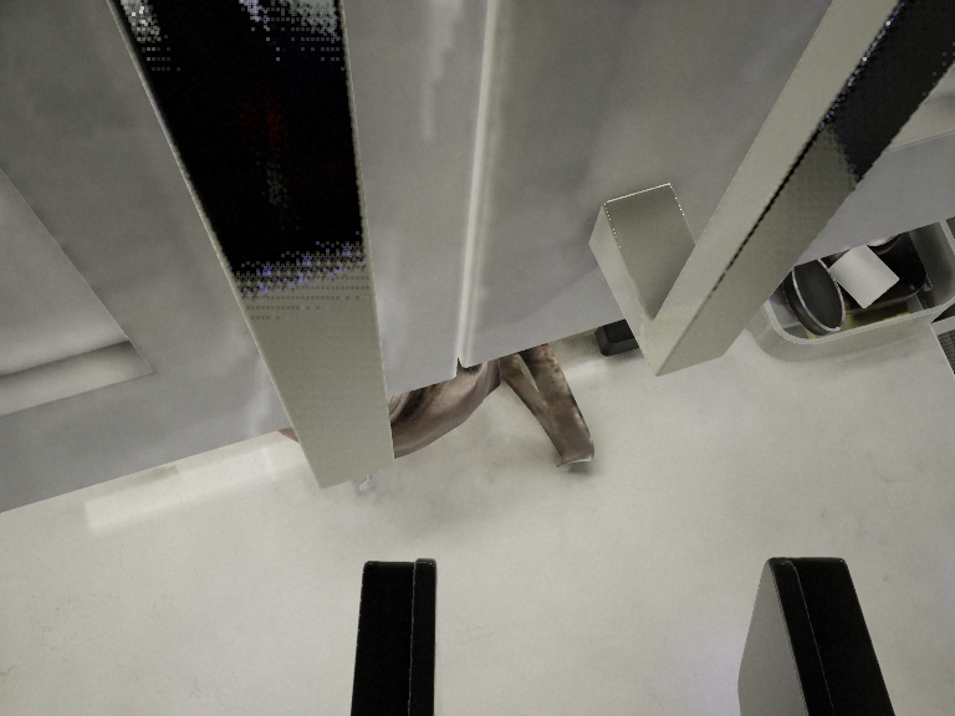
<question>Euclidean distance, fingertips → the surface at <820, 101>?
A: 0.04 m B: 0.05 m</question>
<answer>B</answer>
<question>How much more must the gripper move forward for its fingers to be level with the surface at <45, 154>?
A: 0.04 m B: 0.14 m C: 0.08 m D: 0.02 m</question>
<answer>A</answer>
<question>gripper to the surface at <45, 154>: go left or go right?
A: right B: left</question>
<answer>B</answer>
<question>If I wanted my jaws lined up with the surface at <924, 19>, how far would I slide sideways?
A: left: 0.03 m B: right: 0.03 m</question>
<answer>B</answer>
